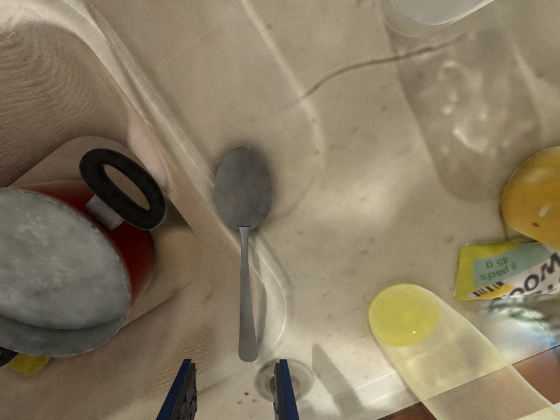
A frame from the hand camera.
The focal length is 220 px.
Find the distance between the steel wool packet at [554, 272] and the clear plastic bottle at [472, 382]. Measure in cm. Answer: 13.8 cm
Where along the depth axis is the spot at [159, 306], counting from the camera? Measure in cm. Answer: 28.9 cm
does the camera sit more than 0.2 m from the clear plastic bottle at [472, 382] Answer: No
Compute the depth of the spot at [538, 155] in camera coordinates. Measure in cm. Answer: 17.3 cm
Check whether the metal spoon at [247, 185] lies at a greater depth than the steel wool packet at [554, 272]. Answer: No
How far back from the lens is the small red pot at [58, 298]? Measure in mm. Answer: 225 mm
